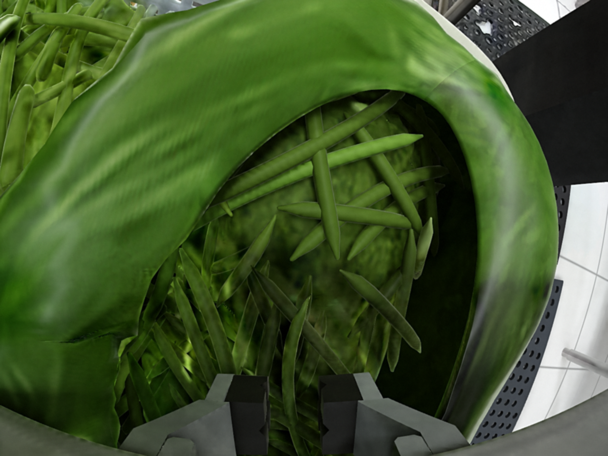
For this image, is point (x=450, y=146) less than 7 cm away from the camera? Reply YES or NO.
NO
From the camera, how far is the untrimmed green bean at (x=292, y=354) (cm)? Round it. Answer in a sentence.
Relative to the camera, the untrimmed green bean at (x=292, y=354) sits at a depth of 9 cm.
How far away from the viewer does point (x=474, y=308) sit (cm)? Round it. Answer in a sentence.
Point (x=474, y=308) appears at a camera distance of 8 cm.
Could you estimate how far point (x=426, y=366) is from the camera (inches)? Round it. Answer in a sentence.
Point (x=426, y=366) lies at roughly 5 in from the camera.
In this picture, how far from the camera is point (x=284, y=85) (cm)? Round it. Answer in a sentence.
The camera is separated from point (x=284, y=85) by 7 cm.
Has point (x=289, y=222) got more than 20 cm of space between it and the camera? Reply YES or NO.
NO
